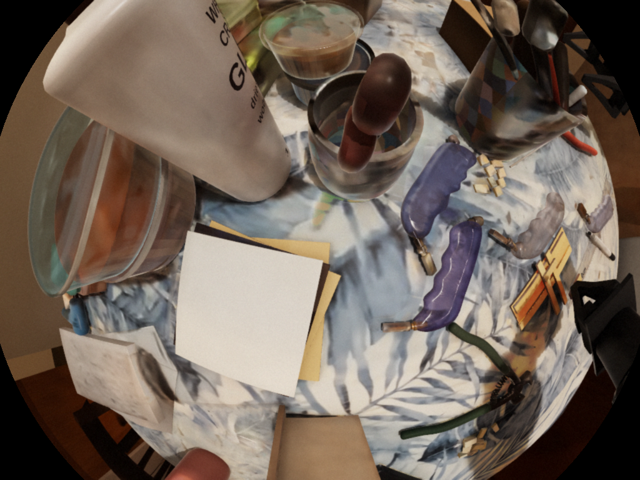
Relative to the camera, is the purple tool handle at x=421, y=194 farther off than pixel x=105, y=146? Format: JSON
Answer: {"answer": true}
How far from the camera would you say pixel x=355, y=84 is? Report lengths in cm. Format: JSON
Answer: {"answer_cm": 15.6}
Compute the norm of the vector from the purple tool handle at x=421, y=194 to pixel x=105, y=146. Report lengths in cm. Format: JSON
Answer: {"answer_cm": 26.0}
Pixel x=232, y=52 or pixel x=368, y=51, farther from camera? Format: JSON
Answer: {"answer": "pixel x=368, y=51"}
Distance between pixel x=452, y=425 and pixel x=232, y=52 please
Report lengths in cm. Format: JSON
Answer: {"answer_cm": 39.9}
Compare the depth of pixel x=452, y=425 and pixel x=134, y=387; which is closer to the camera? Format: JSON
Answer: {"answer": "pixel x=452, y=425"}
